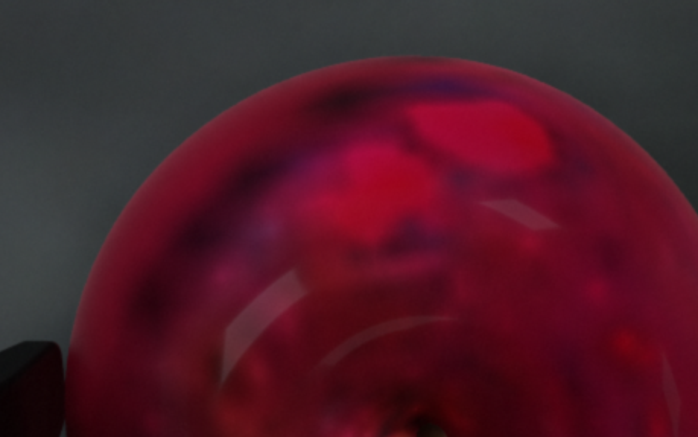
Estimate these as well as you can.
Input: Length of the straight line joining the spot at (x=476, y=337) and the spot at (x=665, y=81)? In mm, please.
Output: 88
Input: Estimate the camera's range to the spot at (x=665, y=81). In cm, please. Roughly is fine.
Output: 15
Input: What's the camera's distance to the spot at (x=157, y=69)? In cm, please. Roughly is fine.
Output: 15
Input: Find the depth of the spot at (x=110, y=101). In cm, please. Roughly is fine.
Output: 15
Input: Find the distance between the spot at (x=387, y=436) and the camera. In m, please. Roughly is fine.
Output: 0.09
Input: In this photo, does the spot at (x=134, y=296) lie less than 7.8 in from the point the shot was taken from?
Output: Yes.
